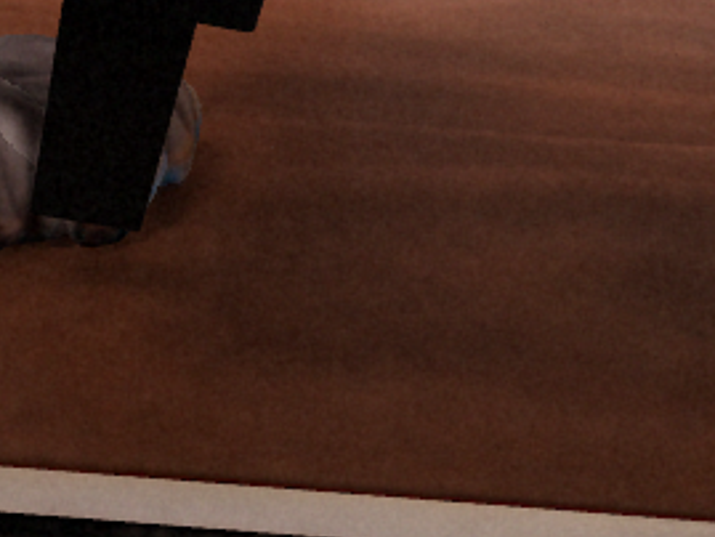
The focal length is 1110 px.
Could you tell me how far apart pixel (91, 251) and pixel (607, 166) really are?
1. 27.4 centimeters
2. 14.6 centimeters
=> 2. 14.6 centimeters
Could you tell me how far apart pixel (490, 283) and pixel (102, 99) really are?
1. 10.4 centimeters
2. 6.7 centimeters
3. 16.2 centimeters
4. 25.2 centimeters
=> 1. 10.4 centimeters
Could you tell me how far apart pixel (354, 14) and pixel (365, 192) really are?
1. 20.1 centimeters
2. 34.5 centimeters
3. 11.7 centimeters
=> 3. 11.7 centimeters
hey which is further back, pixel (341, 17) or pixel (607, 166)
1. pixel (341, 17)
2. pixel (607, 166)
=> 1. pixel (341, 17)
